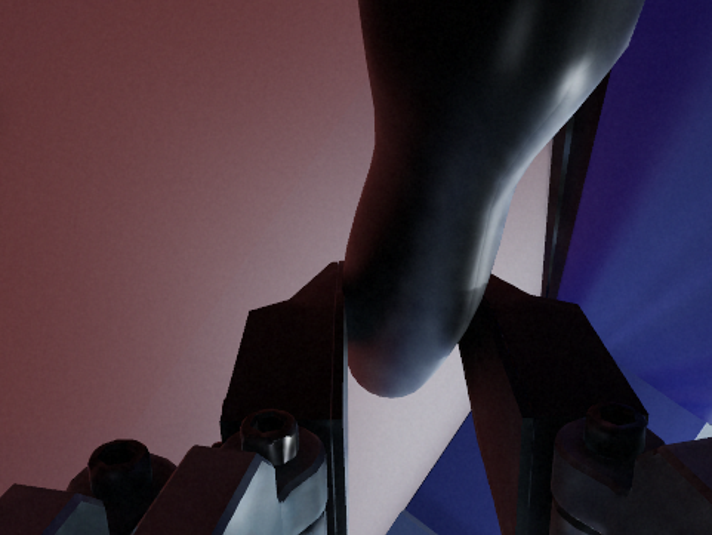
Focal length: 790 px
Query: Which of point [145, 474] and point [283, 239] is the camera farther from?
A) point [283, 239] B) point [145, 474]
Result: A
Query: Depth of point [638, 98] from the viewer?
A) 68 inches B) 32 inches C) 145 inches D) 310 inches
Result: A
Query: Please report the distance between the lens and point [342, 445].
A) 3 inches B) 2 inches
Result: A
